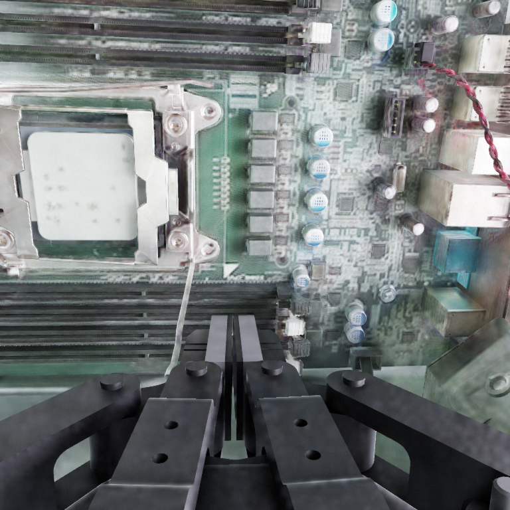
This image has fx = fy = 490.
Operator: Along the approach vector, what's the offset from the TCP to the spot at <226, 80>? No need to be exact. Write numbers in words.
Robot: Six centimetres
Operator: To get the spot at <364, 239> straight ahead of the gripper, up or down in its camera view?
Robot: Up
Operator: In the direction the fingers point, how far is the spot at <364, 239> ahead of the jaws? No need to be exact. Write numbers in words.
Robot: Seven centimetres
Operator: how far forward must the claw go to be level with the spot at <121, 278>
No need to be exact. Write numbers in words.
Robot: Six centimetres
Operator: Where does the spot at <364, 239> sit, left or right, with respect to the gripper?
Robot: Right
Operator: tell me up or down in the wrist image to point at the spot at <226, 80>
Robot: Up
